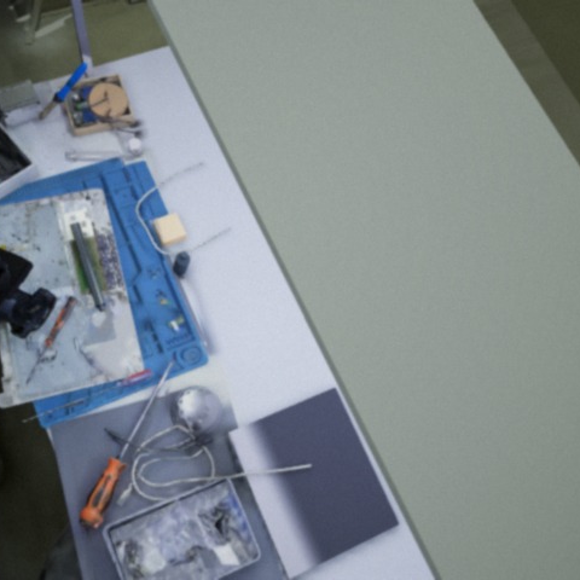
What's the camera depth reading for the orange large screwdriver located at column 102, row 498? about 1.20 metres
In this picture, how far from the camera is the dark grey rectangular slab located at column 324, row 491? about 1.28 metres
Width of the dark grey rectangular slab located at column 324, row 491 please. about 0.21 metres
